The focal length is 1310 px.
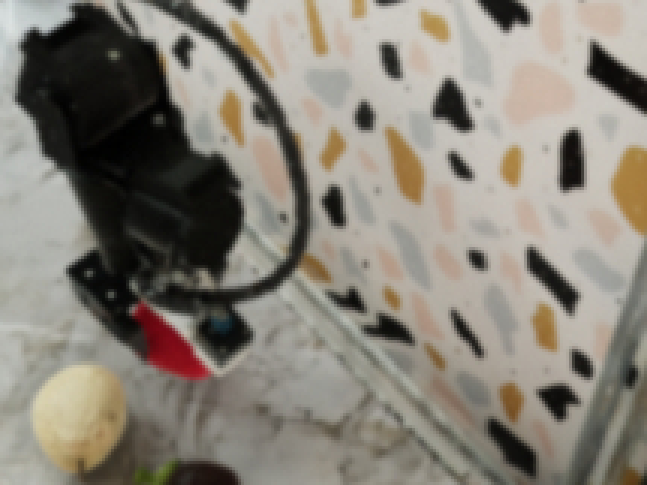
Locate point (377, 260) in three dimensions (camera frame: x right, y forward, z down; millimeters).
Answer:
(45, 1109, 15)

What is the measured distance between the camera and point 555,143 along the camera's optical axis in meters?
0.858

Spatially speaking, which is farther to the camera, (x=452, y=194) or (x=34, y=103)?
(x=452, y=194)

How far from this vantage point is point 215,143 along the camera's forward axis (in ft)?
4.142

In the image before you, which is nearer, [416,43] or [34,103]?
[34,103]

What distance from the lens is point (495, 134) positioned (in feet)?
2.979

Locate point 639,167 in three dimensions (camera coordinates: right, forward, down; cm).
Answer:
(19.0, 80.0, -4.5)

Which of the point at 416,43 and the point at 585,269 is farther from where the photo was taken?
the point at 416,43

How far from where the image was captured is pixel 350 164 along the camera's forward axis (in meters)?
1.082

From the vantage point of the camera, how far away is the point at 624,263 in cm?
84.8

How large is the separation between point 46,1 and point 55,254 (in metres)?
0.344

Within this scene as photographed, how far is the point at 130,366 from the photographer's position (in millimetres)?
1062

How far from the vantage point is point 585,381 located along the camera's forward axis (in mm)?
936

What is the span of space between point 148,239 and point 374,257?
295 mm

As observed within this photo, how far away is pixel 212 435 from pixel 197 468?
0.090m

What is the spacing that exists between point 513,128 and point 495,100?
2.2 centimetres

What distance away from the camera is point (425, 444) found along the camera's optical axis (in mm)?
1052
